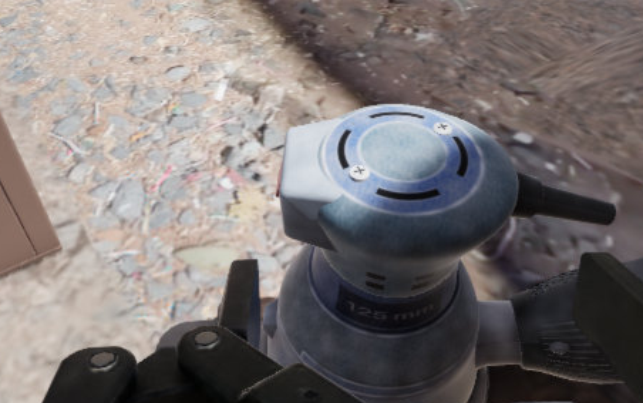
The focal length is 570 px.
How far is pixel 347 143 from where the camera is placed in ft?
0.663

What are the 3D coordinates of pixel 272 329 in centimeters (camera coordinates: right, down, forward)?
(-2.4, 6.1, 27.7)

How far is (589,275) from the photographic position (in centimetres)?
15.3

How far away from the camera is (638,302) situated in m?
0.130

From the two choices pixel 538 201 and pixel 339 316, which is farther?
pixel 339 316

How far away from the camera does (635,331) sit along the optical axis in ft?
0.433

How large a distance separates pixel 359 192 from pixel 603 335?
8.0 cm

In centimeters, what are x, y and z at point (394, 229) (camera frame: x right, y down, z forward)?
(2.3, 0.9, 18.2)

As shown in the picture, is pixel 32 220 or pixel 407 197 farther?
pixel 32 220

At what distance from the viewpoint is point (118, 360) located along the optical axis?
10.5 cm

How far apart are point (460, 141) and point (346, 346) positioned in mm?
93

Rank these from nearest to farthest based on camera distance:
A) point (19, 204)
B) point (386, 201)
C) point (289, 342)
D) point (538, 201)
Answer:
point (386, 201) → point (538, 201) → point (289, 342) → point (19, 204)

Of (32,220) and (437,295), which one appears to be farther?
(32,220)

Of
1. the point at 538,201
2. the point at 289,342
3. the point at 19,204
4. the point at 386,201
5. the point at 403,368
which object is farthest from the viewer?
the point at 19,204

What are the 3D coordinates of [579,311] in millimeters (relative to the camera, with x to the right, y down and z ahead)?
(70, 30, 159)

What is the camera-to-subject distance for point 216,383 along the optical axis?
9.9 centimetres

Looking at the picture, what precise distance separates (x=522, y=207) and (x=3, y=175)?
0.256 m

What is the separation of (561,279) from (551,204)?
0.260 feet

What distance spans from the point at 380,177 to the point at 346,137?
23 mm

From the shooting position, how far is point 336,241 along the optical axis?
0.196 metres

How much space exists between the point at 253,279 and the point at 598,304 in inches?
3.45

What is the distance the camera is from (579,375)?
0.264 m

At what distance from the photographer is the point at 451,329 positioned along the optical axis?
0.778 feet
